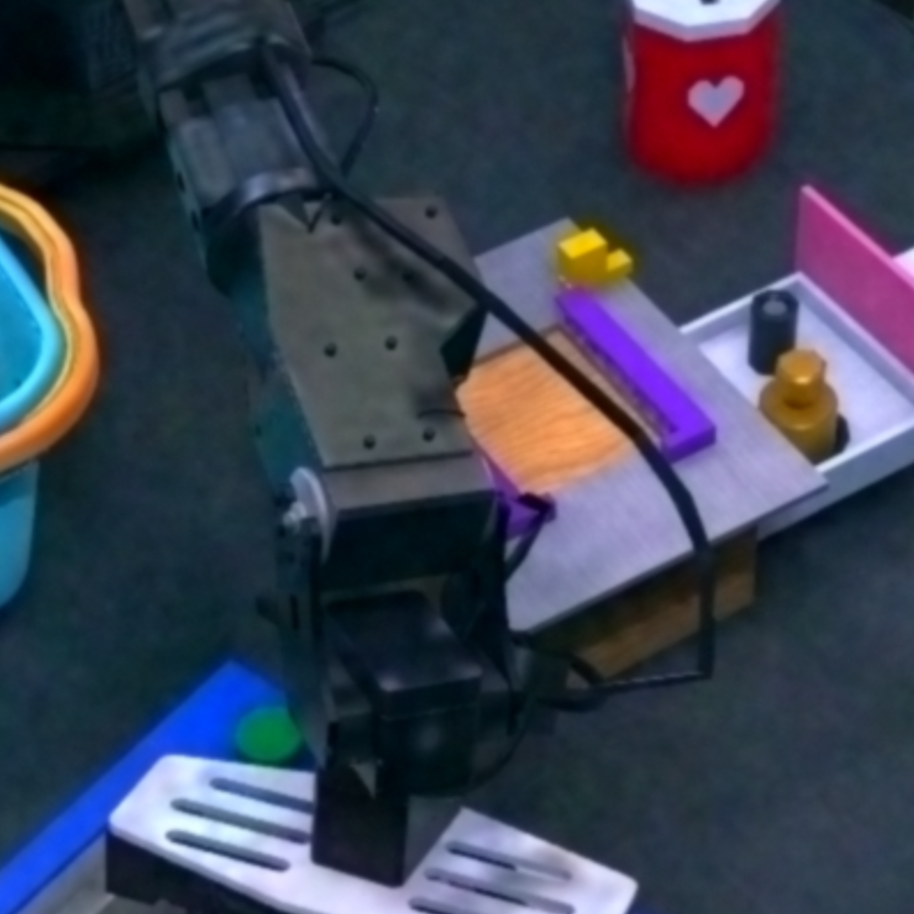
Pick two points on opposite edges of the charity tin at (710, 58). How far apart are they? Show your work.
Physical span ≈ 6.8 cm
Opposite edges: (621, 58), (775, 58)
Span in the image = 775 − 621 = 154 px
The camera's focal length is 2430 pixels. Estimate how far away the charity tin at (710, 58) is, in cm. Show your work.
Distance = focal length × physical span / span in the image = 2430 × 6.8 / 154 = 107.3 cm
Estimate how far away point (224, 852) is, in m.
0.722
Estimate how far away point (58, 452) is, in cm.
100.9
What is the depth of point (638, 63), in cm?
106.3
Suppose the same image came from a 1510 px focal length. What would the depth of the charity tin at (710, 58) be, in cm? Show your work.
Distance = focal length × physical span / span in the image = 1510 × 6.8 / 154 = 66.7 cm
